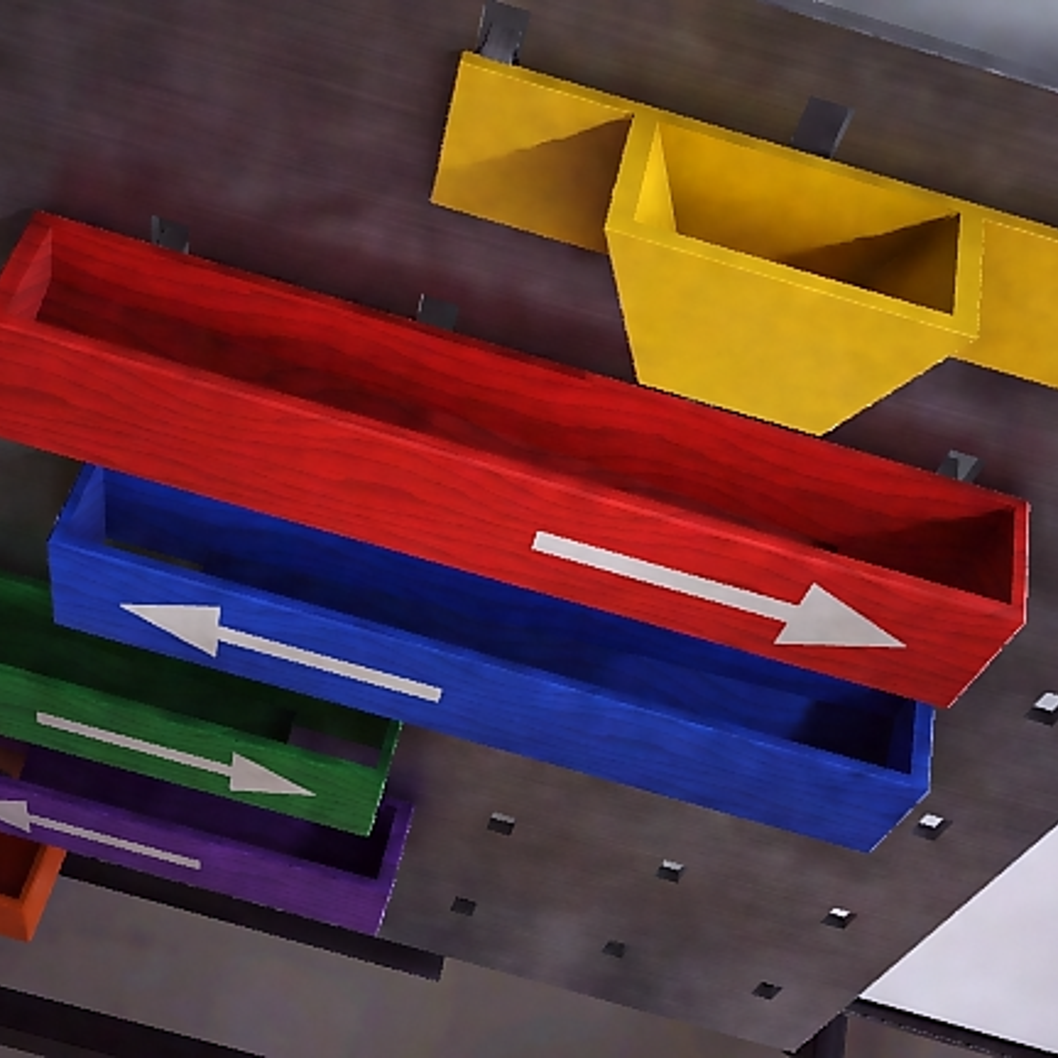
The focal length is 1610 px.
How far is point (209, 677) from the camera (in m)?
0.411
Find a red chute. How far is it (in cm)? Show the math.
Location: (794, 532)
Endpoints: (470, 573), (533, 355)
Size in pixels = √((533 - 470)² + (573 - 355)²) = 227 px
Real size ≈ 4.3 cm
Depth = focal length · real size / size in pixels = 1610 · 4.3 / 227 = 30.5 cm
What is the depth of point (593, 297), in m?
0.280
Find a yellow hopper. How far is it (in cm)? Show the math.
Location: (777, 270)
Endpoints: (732, 410), (809, 154)
Size in pixels = √((809 - 732)² + (410 - 154)²) = 267 px
Real size ≈ 4.0 cm
Depth = focal length · real size / size in pixels = 1610 · 4.0 / 267 = 24.1 cm
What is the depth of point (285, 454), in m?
0.285
